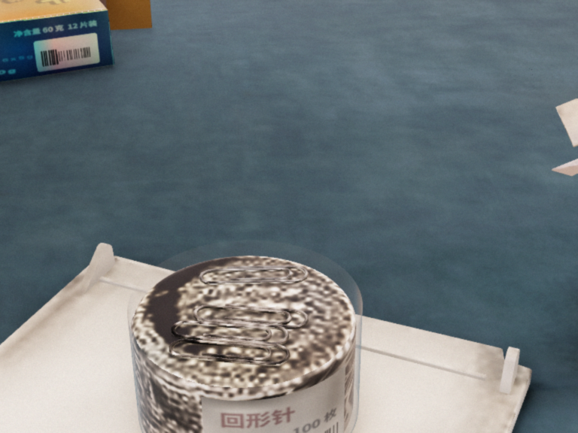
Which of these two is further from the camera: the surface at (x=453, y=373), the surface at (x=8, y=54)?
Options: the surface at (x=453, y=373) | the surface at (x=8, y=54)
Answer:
the surface at (x=8, y=54)
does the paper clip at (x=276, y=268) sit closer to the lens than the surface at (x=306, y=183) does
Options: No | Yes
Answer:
Yes
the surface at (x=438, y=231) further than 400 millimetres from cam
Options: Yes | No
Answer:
No
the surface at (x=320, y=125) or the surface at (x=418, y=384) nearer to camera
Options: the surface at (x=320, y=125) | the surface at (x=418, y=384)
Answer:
the surface at (x=418, y=384)
